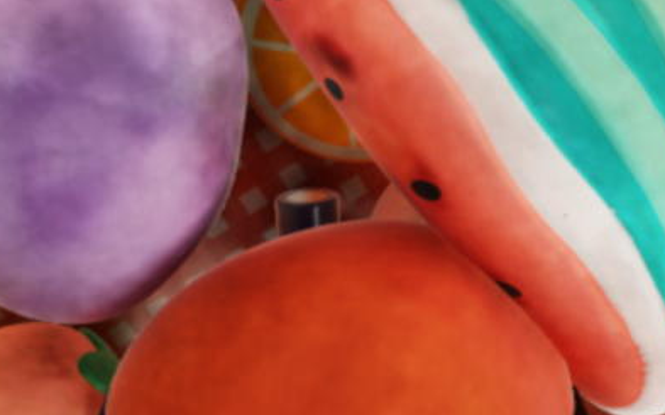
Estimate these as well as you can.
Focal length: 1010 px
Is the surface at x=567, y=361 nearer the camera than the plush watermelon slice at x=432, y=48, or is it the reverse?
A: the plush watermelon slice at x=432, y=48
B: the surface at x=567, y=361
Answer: A
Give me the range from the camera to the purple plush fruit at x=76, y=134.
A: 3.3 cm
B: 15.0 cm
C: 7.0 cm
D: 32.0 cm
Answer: B
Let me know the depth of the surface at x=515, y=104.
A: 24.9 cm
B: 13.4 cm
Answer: B
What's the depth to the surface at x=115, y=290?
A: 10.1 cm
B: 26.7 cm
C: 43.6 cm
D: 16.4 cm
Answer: D
